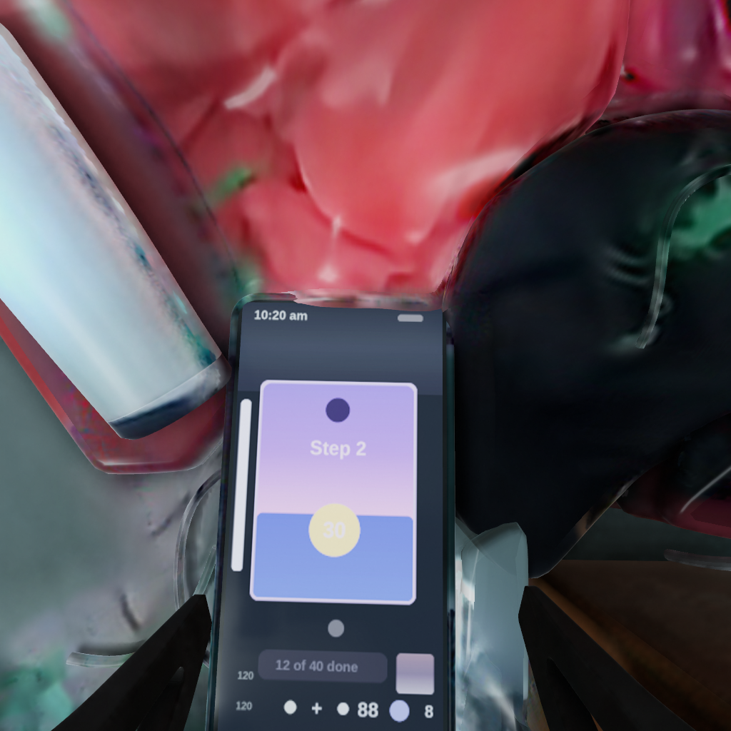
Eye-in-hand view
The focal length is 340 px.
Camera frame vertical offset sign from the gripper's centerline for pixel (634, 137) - Up.
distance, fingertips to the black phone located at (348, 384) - 6.6cm.
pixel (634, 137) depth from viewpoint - 7.7cm.
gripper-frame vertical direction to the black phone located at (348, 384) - Up.
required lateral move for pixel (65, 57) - Left.
